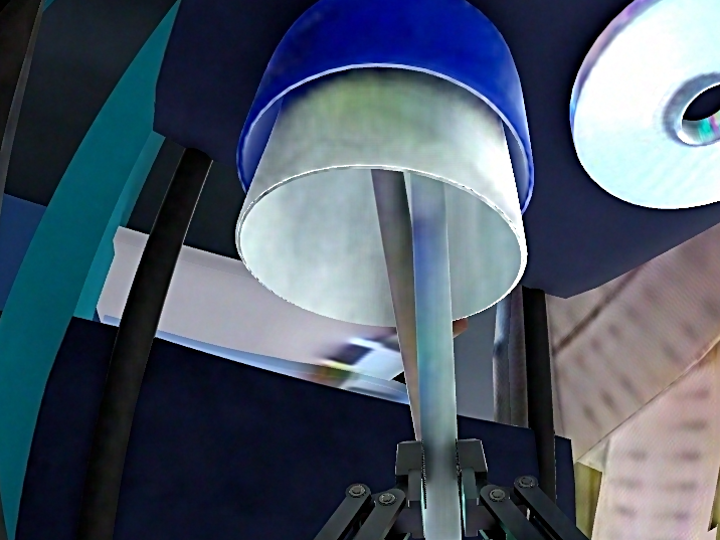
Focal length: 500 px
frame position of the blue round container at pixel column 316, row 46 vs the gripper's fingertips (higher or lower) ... higher
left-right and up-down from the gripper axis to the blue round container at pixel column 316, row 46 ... 4.0 cm to the left / 13.5 cm up
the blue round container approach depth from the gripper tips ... 2.7 cm
